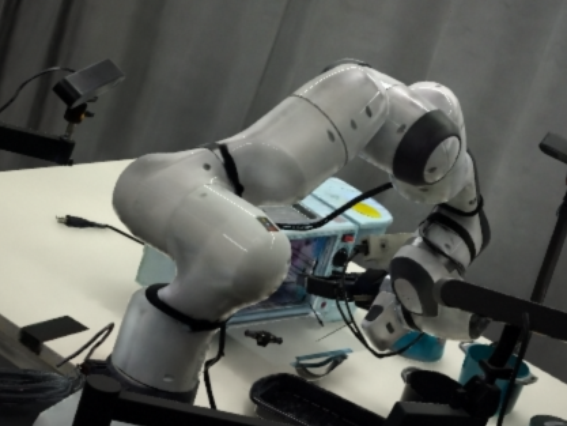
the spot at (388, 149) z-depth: 2.02 m.
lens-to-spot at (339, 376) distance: 2.67 m.
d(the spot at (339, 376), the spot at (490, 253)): 0.67 m.
